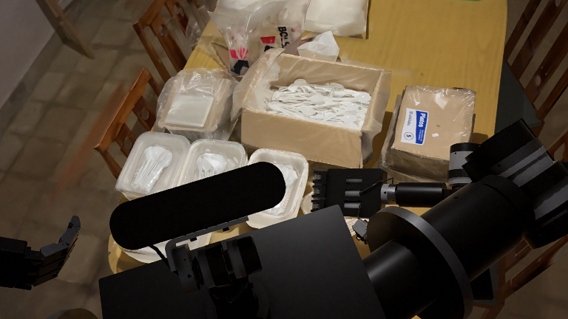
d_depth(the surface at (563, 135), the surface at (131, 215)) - 0.85 m
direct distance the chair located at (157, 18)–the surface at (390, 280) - 1.31 m
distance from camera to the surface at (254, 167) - 0.49 m
